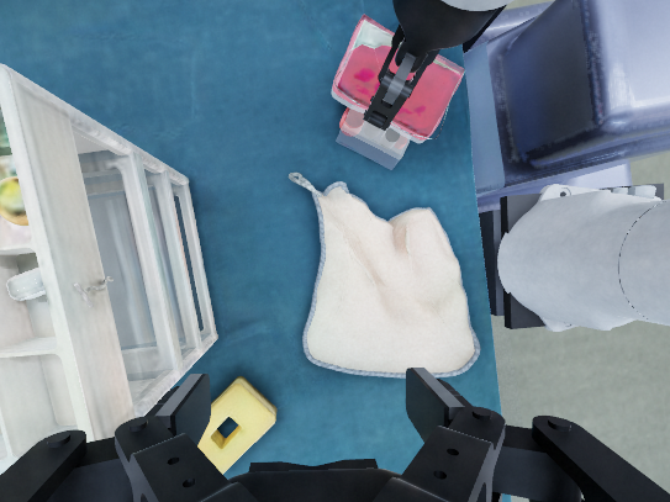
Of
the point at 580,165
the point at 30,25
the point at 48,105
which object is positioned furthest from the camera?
the point at 580,165

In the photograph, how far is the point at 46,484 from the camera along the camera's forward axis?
6.1cm

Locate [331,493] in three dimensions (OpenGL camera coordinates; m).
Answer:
(-0.001, -0.052, -0.063)

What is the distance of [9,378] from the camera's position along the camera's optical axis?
0.499 feet

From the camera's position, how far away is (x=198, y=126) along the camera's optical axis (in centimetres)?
39.4

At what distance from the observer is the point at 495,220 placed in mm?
444

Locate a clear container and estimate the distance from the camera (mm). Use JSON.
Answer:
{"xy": [374, 144], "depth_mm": 393}

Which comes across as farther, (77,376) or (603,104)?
(603,104)

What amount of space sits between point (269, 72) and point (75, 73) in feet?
0.762

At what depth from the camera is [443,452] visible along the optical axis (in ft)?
0.230

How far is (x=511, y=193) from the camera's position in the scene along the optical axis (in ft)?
2.625

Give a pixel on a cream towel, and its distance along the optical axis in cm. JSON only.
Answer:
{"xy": [375, 312], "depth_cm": 39.6}

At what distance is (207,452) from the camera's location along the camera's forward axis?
0.365m

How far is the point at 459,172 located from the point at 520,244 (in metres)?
0.116

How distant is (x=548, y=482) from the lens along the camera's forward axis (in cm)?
8.6

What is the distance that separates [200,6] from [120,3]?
0.094 meters

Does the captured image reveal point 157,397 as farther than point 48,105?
Yes

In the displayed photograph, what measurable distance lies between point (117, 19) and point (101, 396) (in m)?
0.439

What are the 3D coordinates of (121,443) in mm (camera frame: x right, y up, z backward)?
(-57, -51, -76)
